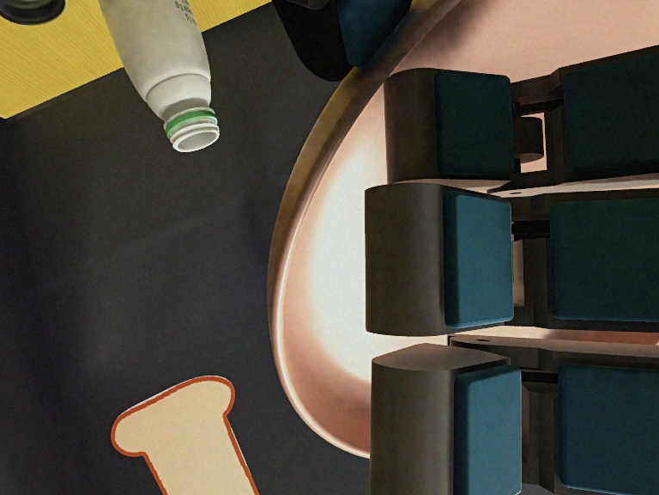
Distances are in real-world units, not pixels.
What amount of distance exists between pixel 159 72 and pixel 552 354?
31.3 centimetres

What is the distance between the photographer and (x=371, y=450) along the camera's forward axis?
7.4 centimetres

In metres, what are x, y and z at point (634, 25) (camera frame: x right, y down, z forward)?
(0.098, -0.072, 0.152)

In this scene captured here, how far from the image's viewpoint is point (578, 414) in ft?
0.277

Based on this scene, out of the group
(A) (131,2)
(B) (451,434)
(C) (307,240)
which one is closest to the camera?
(B) (451,434)

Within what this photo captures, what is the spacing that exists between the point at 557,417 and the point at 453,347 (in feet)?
0.071

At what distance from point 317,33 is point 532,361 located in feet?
0.261

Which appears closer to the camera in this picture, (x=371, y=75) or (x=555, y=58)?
(x=371, y=75)

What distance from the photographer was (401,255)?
0.072 metres

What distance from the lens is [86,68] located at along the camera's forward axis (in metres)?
0.514

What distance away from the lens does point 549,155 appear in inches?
4.29

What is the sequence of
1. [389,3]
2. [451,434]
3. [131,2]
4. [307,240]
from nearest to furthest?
[451,434] → [389,3] → [307,240] → [131,2]

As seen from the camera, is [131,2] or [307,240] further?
[131,2]

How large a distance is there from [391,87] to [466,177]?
26 millimetres

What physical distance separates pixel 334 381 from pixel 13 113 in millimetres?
576

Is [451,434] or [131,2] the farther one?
[131,2]

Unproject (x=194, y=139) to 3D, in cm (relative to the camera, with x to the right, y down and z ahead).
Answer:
(-10.8, -8.6, 35.4)

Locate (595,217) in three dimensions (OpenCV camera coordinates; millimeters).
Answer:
(49, -5, 86)

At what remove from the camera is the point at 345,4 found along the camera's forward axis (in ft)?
0.278

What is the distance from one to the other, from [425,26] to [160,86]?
27.1 cm

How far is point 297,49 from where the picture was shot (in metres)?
0.104

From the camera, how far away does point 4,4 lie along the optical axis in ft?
1.315

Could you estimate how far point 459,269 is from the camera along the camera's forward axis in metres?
0.072
